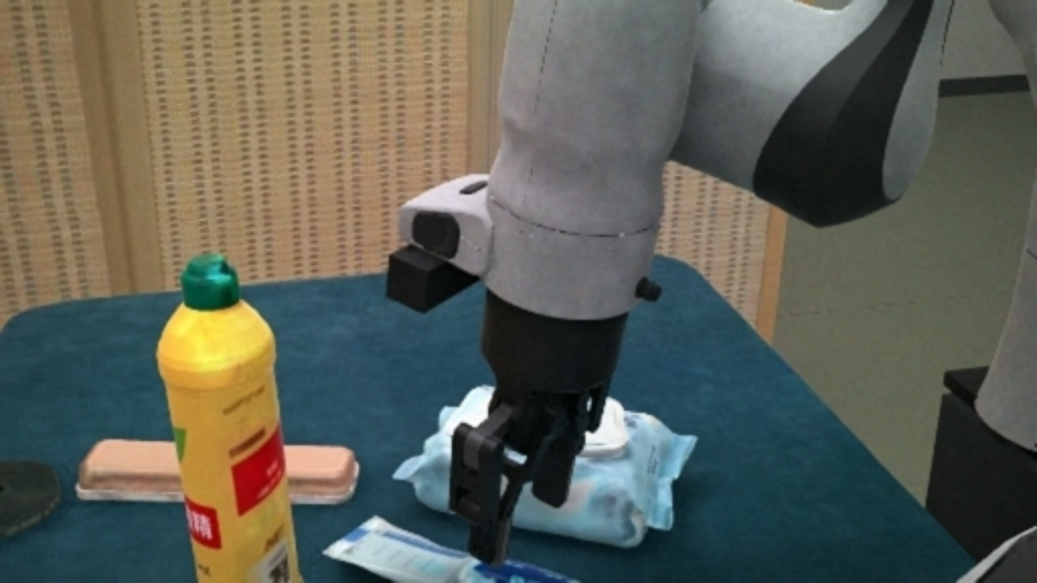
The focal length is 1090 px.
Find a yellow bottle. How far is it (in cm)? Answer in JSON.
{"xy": [240, 509], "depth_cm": 60.2}
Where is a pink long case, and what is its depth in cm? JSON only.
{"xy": [130, 464], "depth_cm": 78.7}
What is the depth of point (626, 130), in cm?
48.0
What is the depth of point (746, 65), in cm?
51.2
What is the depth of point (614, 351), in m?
0.560
